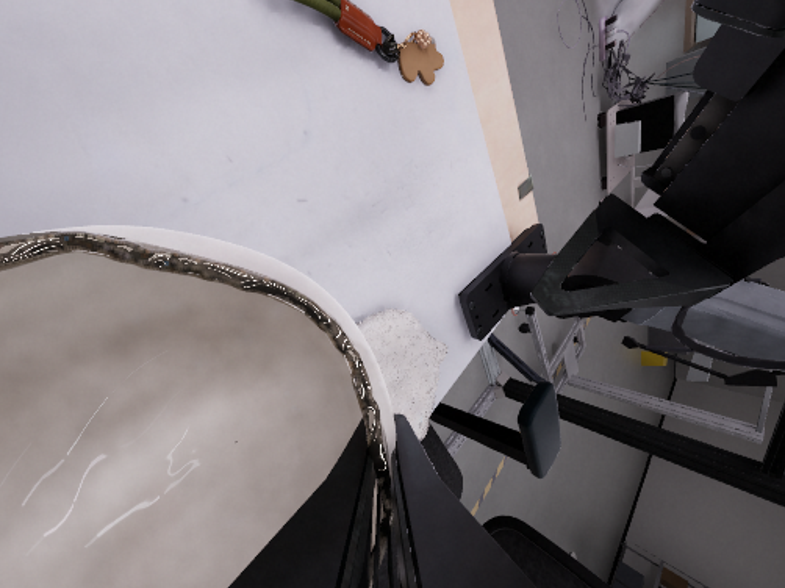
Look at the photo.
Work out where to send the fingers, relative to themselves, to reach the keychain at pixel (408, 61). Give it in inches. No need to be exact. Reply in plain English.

Roughly 1 in to the right, 7 in up and 10 in forward.

